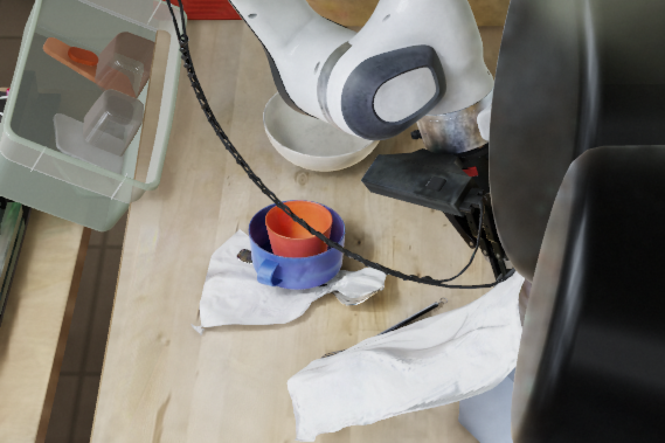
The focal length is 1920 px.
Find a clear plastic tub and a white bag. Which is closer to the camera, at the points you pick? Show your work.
Clear plastic tub: pixel (122, 119), depth ≈ 231.9 cm
White bag: pixel (390, 379), depth ≈ 185.3 cm
Comparison: 185.3 < 231.9
Answer: white bag
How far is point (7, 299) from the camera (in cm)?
216.3
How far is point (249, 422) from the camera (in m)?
1.97
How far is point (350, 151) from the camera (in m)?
2.26
